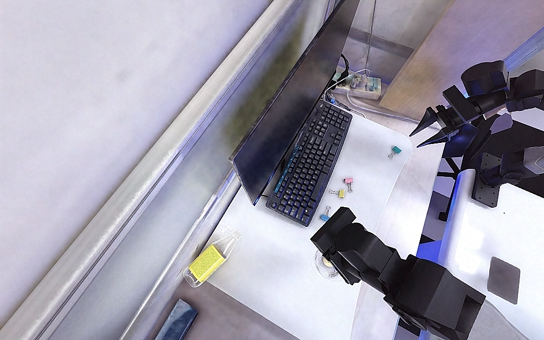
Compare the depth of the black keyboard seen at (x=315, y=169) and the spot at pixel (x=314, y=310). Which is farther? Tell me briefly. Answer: The black keyboard seen at (x=315, y=169).
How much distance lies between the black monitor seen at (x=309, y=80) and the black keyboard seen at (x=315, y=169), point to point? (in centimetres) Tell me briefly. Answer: 30.7 centimeters or so.
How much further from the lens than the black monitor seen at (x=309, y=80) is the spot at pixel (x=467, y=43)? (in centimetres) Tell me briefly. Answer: About 12.4 centimeters further away.
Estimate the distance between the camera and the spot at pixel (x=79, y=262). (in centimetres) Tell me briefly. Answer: Maybe 25.5 centimeters.
